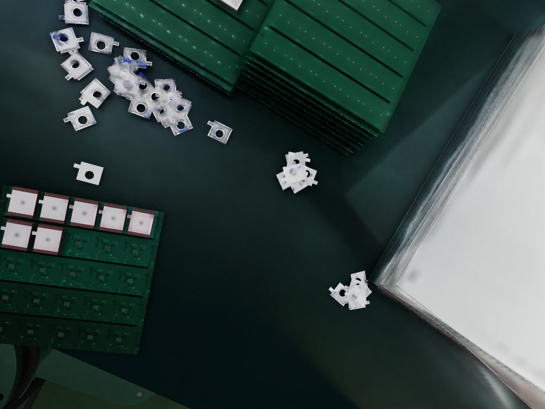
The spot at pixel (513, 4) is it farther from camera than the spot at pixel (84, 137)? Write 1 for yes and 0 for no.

1

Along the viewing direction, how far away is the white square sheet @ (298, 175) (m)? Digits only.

0.283

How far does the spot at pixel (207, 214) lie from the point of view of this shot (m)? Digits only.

0.280

